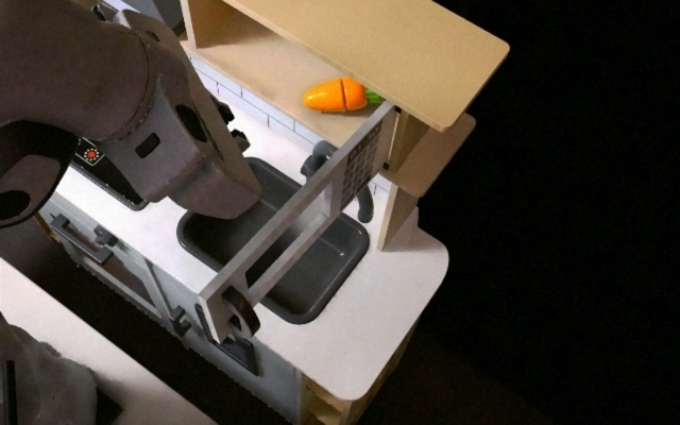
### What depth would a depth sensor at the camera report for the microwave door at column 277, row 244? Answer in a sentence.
From the lens, the microwave door at column 277, row 244 is about 70.3 cm away.

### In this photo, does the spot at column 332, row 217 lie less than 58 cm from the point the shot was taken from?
no

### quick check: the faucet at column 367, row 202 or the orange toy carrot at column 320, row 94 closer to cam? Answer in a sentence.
When the faucet at column 367, row 202 and the orange toy carrot at column 320, row 94 are compared by distance to the camera, the closer is the orange toy carrot.

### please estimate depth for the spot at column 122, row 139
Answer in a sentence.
The camera sees the spot at column 122, row 139 at a depth of 54.7 cm.

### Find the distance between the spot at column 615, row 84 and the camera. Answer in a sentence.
From where the picture was taken, the spot at column 615, row 84 is about 164.3 cm away.

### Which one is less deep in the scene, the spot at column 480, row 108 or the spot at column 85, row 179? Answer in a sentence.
Looking at the spot at column 480, row 108 and the spot at column 85, row 179, the camera sits closer to the spot at column 85, row 179.

